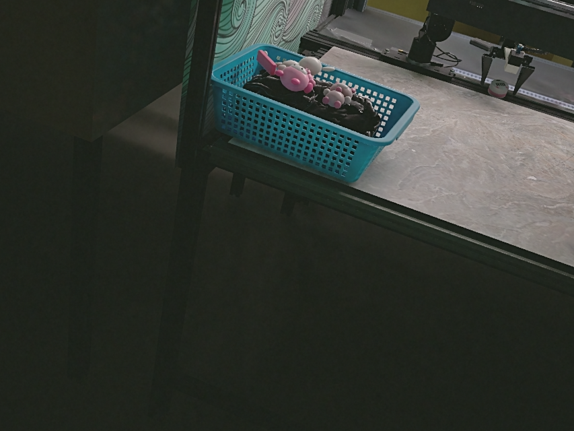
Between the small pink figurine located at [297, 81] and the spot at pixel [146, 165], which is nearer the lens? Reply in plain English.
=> In this photo, of the spot at pixel [146, 165] and the small pink figurine located at [297, 81], the one closer to the camera is the small pink figurine located at [297, 81].
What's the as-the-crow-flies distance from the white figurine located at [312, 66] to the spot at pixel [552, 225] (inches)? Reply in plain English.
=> The real-world distance between the white figurine located at [312, 66] and the spot at pixel [552, 225] is approximately 20.6 in.
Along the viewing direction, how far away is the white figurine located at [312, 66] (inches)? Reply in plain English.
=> From the look of it, the white figurine located at [312, 66] is 46.9 in from the camera.
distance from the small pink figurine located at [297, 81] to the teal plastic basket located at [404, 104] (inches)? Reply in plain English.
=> The teal plastic basket located at [404, 104] lies at a distance from the small pink figurine located at [297, 81] of about 9.5 in.
